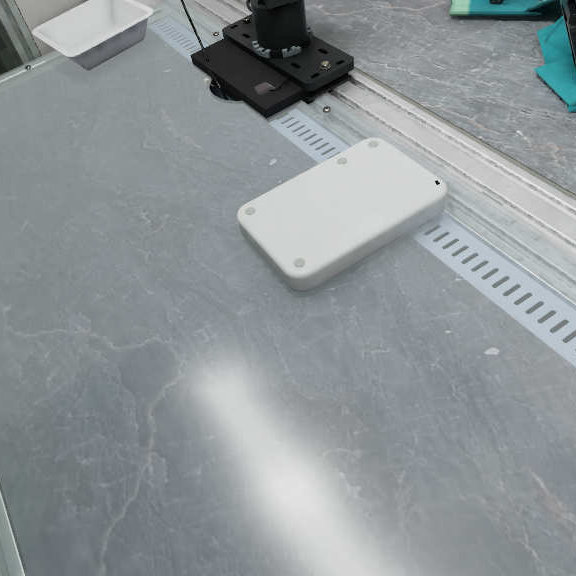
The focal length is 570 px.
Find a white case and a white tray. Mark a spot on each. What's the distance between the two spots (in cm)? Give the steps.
White case: pixel (343, 188), depth ~ 51.5 cm
White tray: pixel (90, 36), depth ~ 86.0 cm
Offset in the image plane ~ 43.1 cm
Depth offset = 86.0 - 51.5 = 34.5 cm
Straight-line distance = sqrt(offset in the image plane**2 + depth offset**2) = sqrt(43.1**2 + 34.5**2) = 55.2 cm
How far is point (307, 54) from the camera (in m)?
0.679
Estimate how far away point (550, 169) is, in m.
0.521
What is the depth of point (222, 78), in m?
0.698
